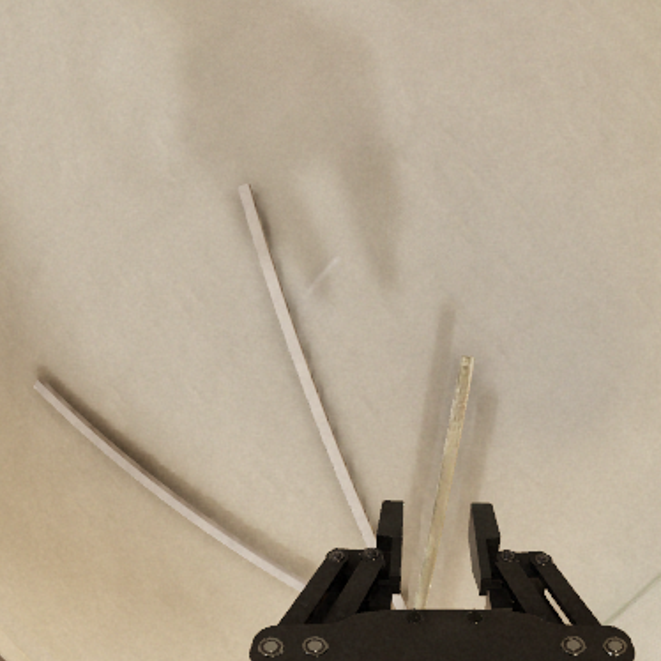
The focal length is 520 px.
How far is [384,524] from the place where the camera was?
161mm

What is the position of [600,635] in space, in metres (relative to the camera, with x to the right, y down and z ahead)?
(0.060, 0.077, 0.101)

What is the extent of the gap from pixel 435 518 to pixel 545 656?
0.120 m

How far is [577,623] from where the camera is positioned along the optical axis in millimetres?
112

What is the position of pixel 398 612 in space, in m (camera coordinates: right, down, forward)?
(0.014, 0.072, 0.119)

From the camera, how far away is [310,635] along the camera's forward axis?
0.113 metres

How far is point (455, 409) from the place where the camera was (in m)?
0.214

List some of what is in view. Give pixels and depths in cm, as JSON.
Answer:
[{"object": "thin beige strip", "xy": [469, 368], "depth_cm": 21.2}]

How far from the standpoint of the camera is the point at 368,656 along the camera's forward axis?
0.106m

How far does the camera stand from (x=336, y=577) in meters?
0.140

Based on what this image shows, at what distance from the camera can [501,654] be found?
10.2 centimetres

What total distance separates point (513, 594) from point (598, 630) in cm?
2.8

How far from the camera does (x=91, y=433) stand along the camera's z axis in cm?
23.6

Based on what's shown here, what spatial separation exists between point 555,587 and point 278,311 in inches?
6.05
